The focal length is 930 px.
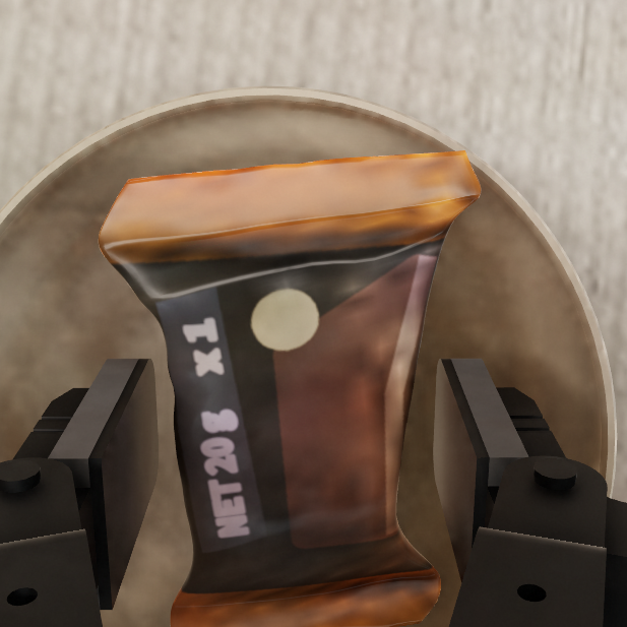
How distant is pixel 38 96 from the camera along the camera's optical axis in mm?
209

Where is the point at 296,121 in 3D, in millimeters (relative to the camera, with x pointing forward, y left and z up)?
(163, 3, 34)

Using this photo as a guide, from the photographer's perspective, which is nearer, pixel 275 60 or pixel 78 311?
pixel 78 311

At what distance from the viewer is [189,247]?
0.453ft

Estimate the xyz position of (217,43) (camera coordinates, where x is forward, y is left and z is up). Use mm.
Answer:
(210, 22, 62)

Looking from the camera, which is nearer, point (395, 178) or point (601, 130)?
point (395, 178)

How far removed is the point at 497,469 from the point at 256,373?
0.134 feet

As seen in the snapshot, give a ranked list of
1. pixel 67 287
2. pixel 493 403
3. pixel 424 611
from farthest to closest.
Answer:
pixel 67 287 → pixel 424 611 → pixel 493 403

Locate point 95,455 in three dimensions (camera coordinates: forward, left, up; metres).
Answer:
(0.117, 0.027, -0.018)

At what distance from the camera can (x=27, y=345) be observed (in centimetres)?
17.5

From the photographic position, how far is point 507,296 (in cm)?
17.2

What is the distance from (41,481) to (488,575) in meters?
0.054

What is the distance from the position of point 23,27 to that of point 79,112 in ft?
0.076

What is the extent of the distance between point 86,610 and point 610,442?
9.6 centimetres

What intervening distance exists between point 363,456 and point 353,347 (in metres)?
0.018

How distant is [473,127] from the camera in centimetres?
21.0

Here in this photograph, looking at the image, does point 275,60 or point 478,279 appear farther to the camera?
point 275,60

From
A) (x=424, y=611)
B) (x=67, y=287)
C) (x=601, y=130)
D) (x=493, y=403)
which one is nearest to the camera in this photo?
(x=493, y=403)

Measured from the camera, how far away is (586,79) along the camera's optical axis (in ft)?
0.690

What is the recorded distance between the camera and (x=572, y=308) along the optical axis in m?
0.157

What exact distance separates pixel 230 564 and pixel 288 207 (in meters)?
0.059

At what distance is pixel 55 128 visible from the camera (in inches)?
8.22

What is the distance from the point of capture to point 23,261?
163mm
